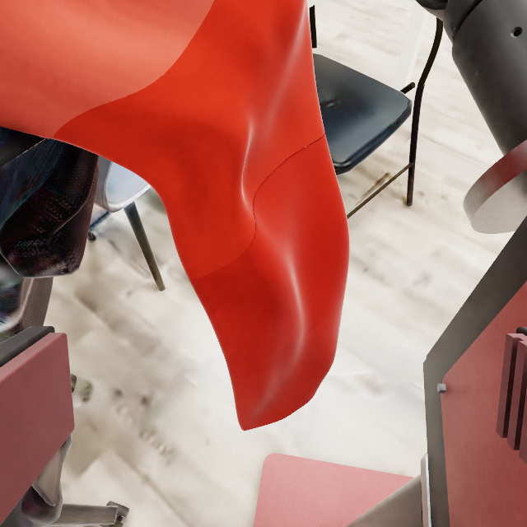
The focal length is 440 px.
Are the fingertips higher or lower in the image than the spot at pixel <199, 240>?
Lower.
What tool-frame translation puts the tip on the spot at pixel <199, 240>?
Left 0.024 metres, then up 0.023 metres, then forward 0.034 metres.
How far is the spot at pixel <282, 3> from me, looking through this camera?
Approx. 0.099 metres.
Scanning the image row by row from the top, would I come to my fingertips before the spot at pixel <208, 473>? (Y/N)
Y.
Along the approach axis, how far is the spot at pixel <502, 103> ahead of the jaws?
Approx. 0.217 metres.
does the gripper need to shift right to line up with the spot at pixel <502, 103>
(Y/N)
Y.
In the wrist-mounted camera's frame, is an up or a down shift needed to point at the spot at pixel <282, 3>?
Up.
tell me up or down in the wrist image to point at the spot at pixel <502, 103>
Up.
